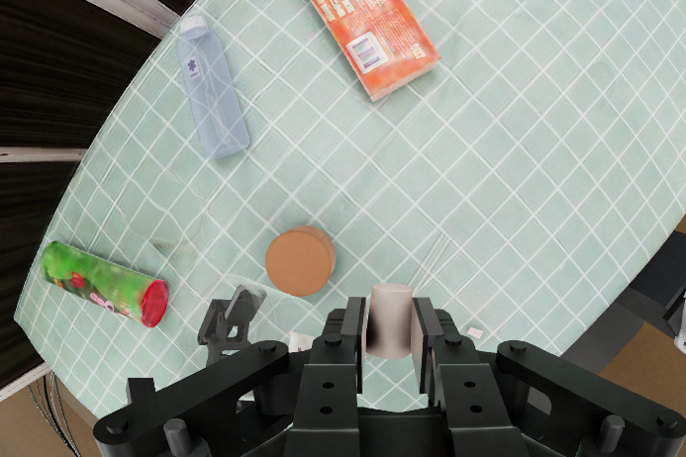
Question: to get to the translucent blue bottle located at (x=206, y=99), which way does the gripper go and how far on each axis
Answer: The fingertips need to go 19.4 cm left, 13.5 cm up and 27.0 cm forward.

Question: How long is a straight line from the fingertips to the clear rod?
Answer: I estimate 30.9 cm.

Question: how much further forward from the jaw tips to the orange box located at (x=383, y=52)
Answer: I'd say 26.6 cm.

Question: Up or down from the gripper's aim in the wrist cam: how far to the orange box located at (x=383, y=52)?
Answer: 17.6 cm up.

